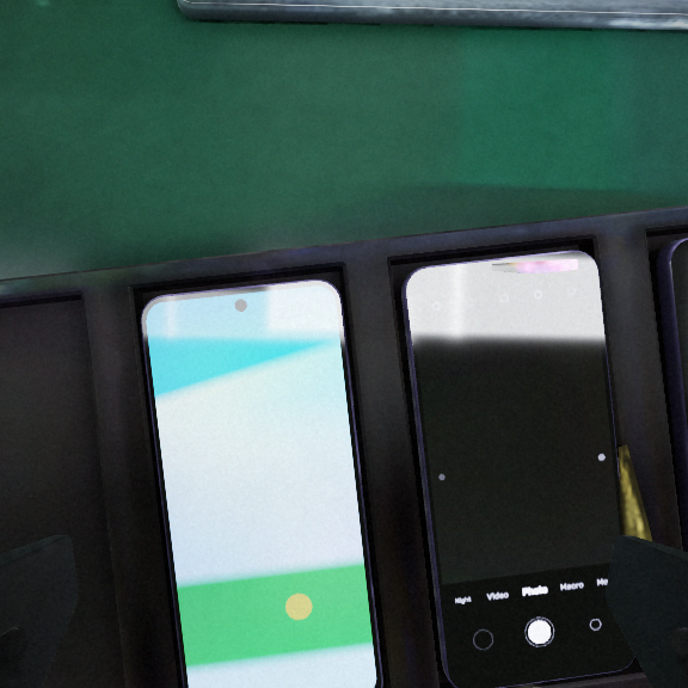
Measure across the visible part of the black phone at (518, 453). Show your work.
Real size ≈ 16.3 cm
Edge pixels: (497, 258), (543, 681)
Apparent size = √((543 - 497)² + (681 - 258)²) = 425 px
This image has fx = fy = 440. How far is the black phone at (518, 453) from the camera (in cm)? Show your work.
Depth = focal length × real size / apparent size = 440 × 16.3 / 425 = 16.9 cm
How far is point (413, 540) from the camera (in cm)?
16.9
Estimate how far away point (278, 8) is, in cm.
18.0
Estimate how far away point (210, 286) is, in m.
0.176
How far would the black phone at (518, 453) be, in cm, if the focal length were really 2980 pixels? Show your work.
Depth = focal length × real size / apparent size = 2980 × 16.3 / 425 = 114.3 cm
